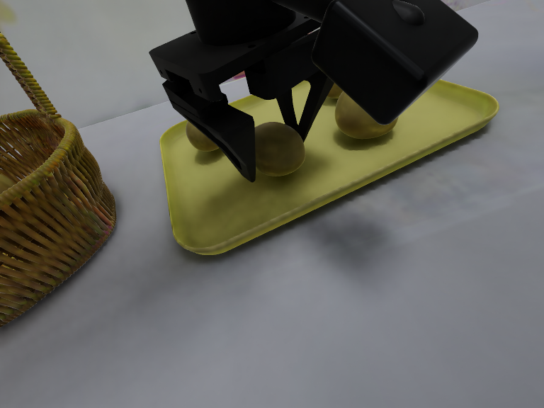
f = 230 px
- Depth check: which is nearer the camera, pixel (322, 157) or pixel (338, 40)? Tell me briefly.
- Looks like pixel (338, 40).
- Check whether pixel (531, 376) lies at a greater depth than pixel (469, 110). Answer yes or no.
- No.
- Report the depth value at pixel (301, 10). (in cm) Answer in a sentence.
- Pixel (301, 10) sits about 9.8 centimeters away.
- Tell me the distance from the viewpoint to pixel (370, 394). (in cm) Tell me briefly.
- 10.8 centimeters, roughly.
